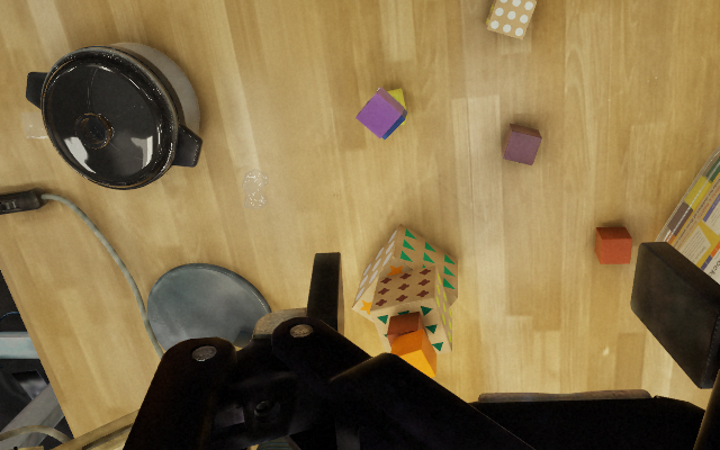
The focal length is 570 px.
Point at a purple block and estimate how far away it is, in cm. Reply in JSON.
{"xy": [377, 110], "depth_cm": 43.1}
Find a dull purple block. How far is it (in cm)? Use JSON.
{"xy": [528, 144], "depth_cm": 47.4}
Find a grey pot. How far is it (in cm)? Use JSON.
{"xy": [179, 101], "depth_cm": 48.8}
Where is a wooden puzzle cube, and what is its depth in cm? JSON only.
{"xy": [413, 286], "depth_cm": 46.6}
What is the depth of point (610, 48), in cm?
45.7
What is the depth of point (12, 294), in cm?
67.2
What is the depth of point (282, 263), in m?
0.59
